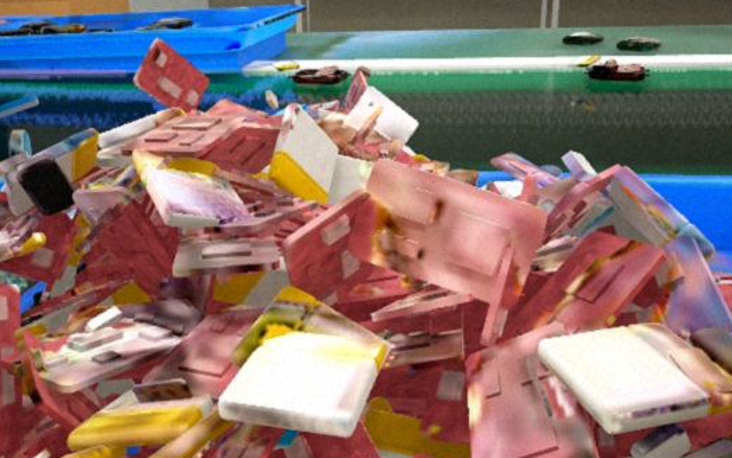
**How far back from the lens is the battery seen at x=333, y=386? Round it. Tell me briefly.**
Somewhere near 9cm.

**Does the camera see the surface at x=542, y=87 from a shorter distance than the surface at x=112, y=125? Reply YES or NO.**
NO

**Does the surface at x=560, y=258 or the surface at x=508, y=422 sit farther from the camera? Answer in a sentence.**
The surface at x=560, y=258 is further away.

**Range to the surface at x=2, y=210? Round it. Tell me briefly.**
Somewhere near 15cm.

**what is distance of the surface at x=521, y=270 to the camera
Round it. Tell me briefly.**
Maybe 11cm.

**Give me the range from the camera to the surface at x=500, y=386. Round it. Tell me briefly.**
Roughly 11cm.

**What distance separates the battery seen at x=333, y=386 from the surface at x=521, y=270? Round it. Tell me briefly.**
Roughly 4cm.

